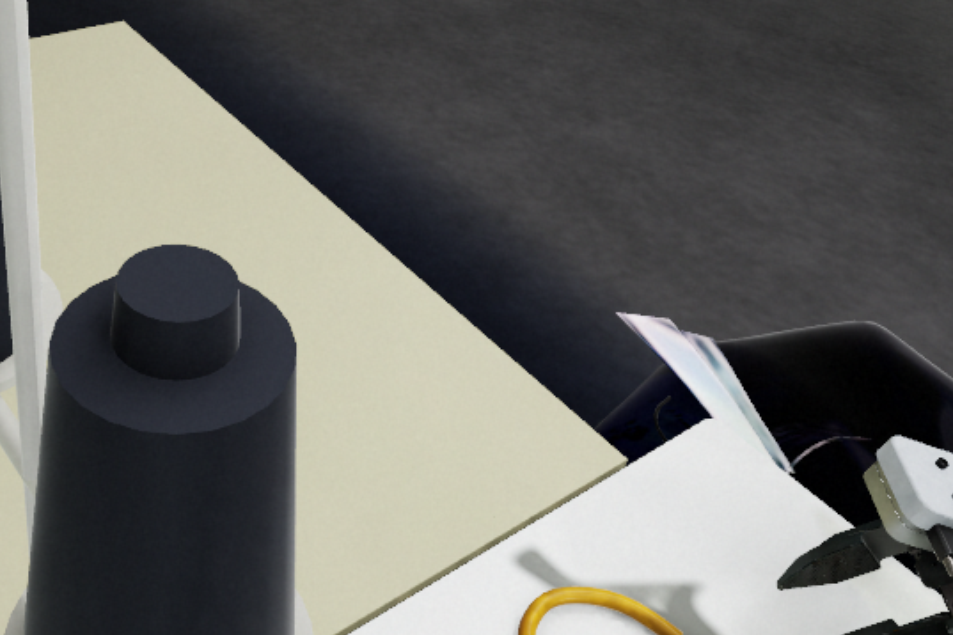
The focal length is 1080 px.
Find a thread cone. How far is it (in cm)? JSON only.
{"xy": [128, 380], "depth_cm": 19.2}
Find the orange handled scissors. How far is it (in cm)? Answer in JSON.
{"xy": [529, 630], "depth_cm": 59.5}
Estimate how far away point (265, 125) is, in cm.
242.3
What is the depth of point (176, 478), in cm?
19.1
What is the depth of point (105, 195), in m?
0.88
